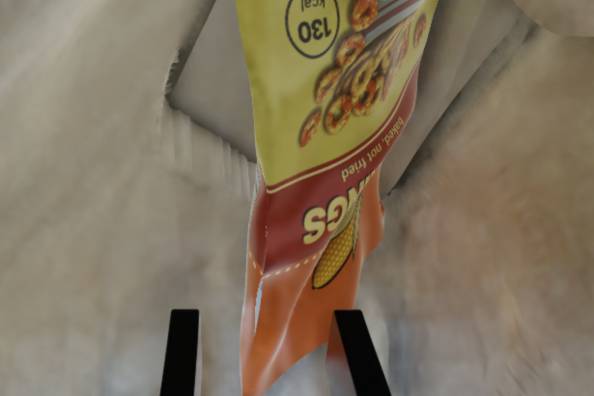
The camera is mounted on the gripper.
Along the approach axis only, how far from the fingertips to the packet at [325, 108] (cm)? A rough figure will do. -> 2 cm
Along the approach axis only, how far from the fingertips to point [417, 188] (cm)? A rough figure will do. -> 9 cm
Along the approach axis only, how far from the fingertips to point [477, 252] (cm)? A rough figure will do. -> 5 cm
